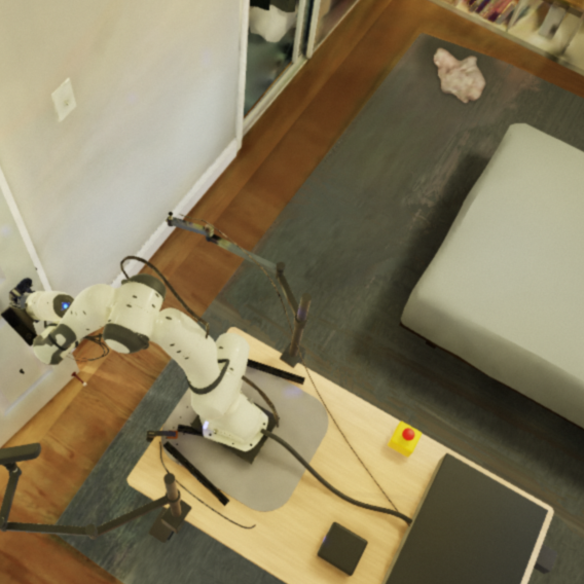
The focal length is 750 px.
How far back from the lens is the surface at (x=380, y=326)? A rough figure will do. 3.5 m
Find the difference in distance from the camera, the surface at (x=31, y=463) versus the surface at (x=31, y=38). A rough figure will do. 1.1 m
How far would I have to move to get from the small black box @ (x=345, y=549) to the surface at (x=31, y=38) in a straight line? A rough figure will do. 1.7 m
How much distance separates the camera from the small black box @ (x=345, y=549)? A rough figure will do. 2.2 m
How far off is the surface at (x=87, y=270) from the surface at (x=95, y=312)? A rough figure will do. 1.2 m
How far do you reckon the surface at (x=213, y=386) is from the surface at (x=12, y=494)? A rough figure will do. 0.6 m
